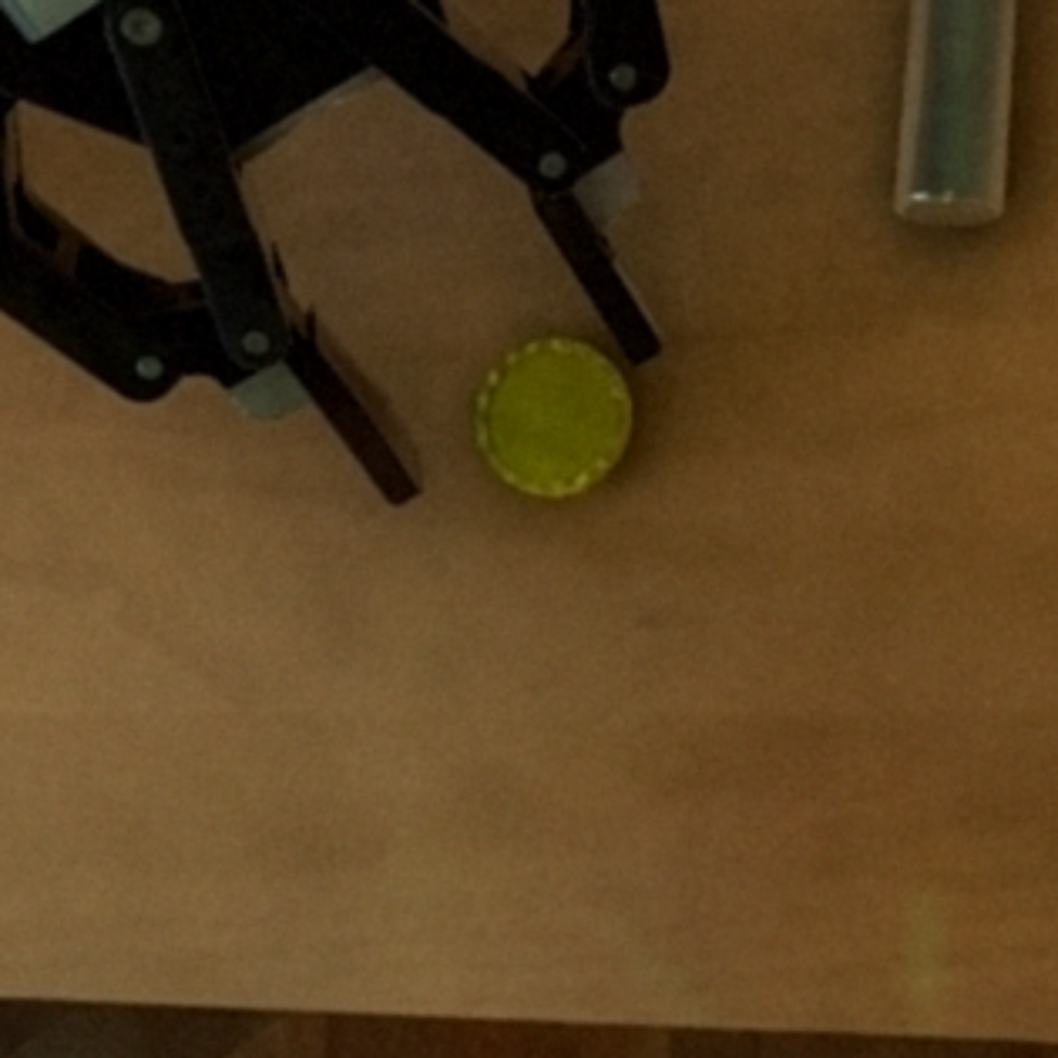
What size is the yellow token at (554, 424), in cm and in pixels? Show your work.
Real size ≈ 3.3 cm
Endpoints: (554, 339), (554, 497)
Size in pixels = 497 − 339 = 158 px
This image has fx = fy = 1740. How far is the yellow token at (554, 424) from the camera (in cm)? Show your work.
Depth = focal length × real size / size in pixels = 1740 × 3.3 / 158 = 36.3 cm
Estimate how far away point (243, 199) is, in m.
0.289
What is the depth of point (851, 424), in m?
0.346
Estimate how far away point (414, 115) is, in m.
0.374
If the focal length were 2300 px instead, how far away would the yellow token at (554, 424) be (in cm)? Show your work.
Depth = focal length × real size / size in pixels = 2300 × 3.3 / 158 = 48.0 cm
